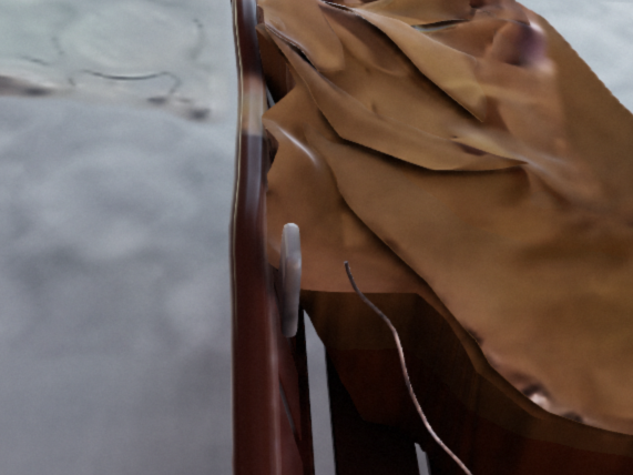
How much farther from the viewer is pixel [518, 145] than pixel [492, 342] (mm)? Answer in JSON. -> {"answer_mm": 217}
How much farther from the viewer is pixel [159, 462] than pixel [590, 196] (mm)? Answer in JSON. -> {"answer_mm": 332}
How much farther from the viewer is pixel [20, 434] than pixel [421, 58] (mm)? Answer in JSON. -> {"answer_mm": 259}
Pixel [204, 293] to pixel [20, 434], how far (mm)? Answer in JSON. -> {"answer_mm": 392}
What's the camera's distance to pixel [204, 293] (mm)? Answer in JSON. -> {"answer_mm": 1644}
